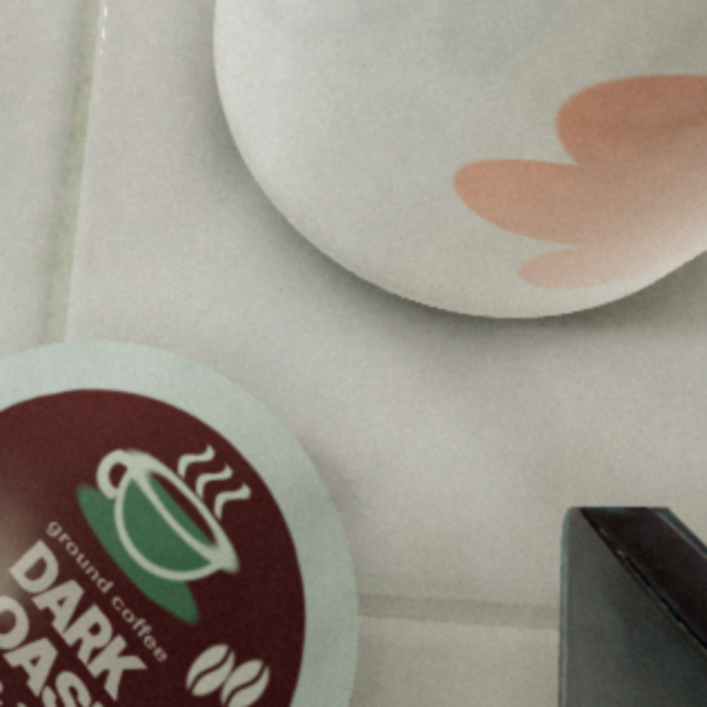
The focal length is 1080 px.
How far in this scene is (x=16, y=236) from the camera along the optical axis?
15.1 centimetres

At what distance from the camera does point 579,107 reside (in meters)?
0.090

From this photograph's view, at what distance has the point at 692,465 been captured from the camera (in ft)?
0.523

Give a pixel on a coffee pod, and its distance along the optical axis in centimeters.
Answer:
(101,659), 9.9 centimeters

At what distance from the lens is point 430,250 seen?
0.133 metres

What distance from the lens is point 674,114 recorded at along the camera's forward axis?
88 millimetres

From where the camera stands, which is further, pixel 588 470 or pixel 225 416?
pixel 588 470

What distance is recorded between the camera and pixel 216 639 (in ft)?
0.333

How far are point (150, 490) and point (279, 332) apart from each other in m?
0.054

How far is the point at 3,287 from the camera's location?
0.489 feet

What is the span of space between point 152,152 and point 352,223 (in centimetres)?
3.8

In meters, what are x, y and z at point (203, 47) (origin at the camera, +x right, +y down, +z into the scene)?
(-0.023, -0.047, 0.160)

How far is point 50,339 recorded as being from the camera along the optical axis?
0.149m

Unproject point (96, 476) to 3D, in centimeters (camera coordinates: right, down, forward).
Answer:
(-2.4, 1.2, 10.2)

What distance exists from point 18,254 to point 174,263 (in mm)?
23
